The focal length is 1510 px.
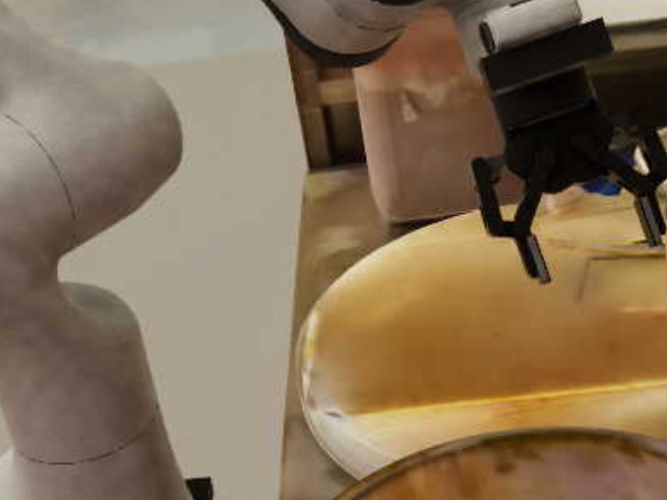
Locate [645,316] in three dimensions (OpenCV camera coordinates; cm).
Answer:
(30.2, 6.5, 146.2)

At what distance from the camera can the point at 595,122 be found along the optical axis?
1120mm

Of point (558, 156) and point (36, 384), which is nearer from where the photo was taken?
point (36, 384)

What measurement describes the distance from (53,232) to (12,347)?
0.09 metres

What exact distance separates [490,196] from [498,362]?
0.35 meters

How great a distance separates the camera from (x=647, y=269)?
1534mm

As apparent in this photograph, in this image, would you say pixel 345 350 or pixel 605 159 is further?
pixel 345 350

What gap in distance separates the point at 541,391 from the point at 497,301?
162mm

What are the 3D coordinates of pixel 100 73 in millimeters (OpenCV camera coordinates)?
(-156, -118, 1008)

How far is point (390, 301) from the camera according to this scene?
5.092 ft

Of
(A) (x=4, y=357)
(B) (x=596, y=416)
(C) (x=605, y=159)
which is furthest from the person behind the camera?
(B) (x=596, y=416)

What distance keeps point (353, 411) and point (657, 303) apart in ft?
1.06

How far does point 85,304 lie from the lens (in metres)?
1.03

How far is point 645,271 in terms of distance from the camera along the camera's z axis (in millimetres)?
1532

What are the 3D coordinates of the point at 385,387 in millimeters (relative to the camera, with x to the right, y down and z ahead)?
(49, 130, 1423)

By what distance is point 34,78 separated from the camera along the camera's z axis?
97.9 centimetres

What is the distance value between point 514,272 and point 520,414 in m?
0.24

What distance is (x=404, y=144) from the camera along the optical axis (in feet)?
5.62

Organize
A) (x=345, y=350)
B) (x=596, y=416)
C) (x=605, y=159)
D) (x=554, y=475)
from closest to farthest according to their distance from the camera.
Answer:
(x=605, y=159) < (x=554, y=475) < (x=596, y=416) < (x=345, y=350)

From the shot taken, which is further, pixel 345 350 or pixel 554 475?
pixel 345 350

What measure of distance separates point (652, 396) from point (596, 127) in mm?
334

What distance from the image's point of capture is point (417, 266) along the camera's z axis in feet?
5.27

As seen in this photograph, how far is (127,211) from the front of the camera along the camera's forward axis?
102.6 cm
